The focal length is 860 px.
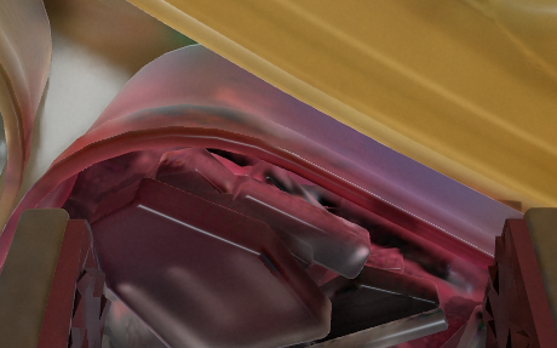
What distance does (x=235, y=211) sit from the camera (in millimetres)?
177

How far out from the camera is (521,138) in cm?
12.4

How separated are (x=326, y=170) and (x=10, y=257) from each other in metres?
0.07

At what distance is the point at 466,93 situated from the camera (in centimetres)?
12.6

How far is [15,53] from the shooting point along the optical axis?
6.29 inches

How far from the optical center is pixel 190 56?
0.646 feet

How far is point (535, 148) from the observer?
4.87 inches

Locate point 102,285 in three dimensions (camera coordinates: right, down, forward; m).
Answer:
(-0.021, 0.013, 0.101)

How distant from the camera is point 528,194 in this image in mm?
110

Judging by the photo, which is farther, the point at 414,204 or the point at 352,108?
the point at 414,204

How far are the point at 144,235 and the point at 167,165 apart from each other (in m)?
0.02

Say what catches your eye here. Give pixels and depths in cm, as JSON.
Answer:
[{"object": "angular plate", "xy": [218, 311], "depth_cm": 17.6}]

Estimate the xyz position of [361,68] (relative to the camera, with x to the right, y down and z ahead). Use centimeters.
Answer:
(1.1, -1.4, 11.5)

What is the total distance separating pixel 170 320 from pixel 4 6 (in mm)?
71

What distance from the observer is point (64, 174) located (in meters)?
0.15

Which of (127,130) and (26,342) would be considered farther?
(127,130)

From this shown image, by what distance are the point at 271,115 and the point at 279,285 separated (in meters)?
0.03

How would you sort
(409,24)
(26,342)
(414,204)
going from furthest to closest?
(414,204) > (409,24) > (26,342)
